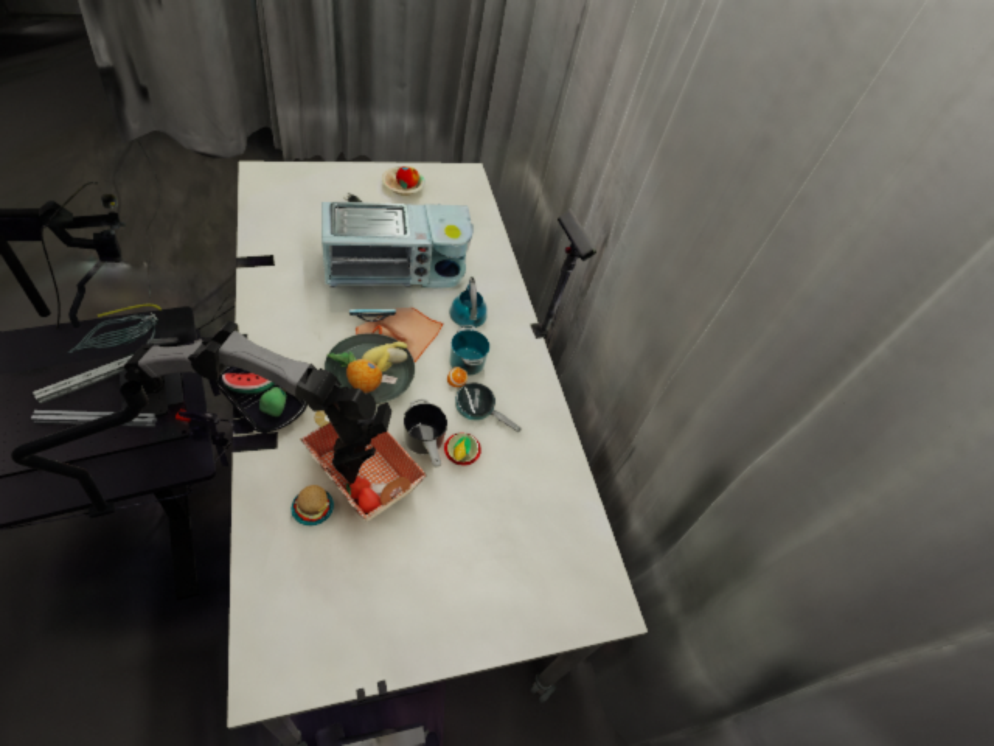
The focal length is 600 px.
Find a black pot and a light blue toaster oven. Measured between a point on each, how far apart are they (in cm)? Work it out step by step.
Black pot: pixel (417, 428), depth ~ 163.7 cm
Light blue toaster oven: pixel (429, 258), depth ~ 184.4 cm
Difference across the image ~ 50.0 cm
Depth difference = 184.4 - 163.7 = 20.7 cm
Straight-line distance = sqrt(difference across the image**2 + depth difference**2) = sqrt(50.0**2 + 20.7**2) = 54.1 cm
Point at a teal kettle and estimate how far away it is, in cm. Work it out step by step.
Location: (468, 310)
Opposite edges: (448, 315), (482, 298)
Apparent size = sqrt((482 - 448)**2 + (315 - 298)**2) = 38 px
Actual size ~ 12.7 cm
Depth = focal length * actual size / apparent size = 600 * 12.7 / 38 = 200.5 cm
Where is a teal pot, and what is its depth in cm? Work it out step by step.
Location: (465, 352)
Opposite edges: (462, 369), (475, 329)
Apparent size = sqrt((475 - 462)**2 + (369 - 329)**2) = 42 px
Actual size ~ 13.0 cm
Depth = focal length * actual size / apparent size = 600 * 13.0 / 42 = 185.7 cm
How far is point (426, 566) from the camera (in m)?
1.416
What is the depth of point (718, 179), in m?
1.175
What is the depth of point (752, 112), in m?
1.069
